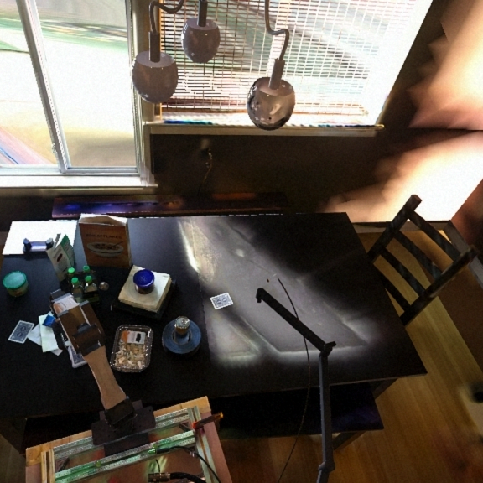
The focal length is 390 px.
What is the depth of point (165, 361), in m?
1.526
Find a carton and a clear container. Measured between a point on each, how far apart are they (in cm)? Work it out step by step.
Carton: at (102, 230), depth: about 160.9 cm
Clear container: at (139, 338), depth: about 150.7 cm
Gap across the image: about 45.6 cm
Depth gap = 160.9 - 150.7 = 10.2 cm
Distance = sqrt(gap across the image^2 + depth gap^2) = sqrt(45.6^2 + 10.2^2) = 46.7 cm
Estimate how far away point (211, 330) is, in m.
1.640
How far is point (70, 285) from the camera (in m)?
1.591
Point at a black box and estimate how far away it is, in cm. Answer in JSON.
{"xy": [150, 318], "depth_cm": 161.4}
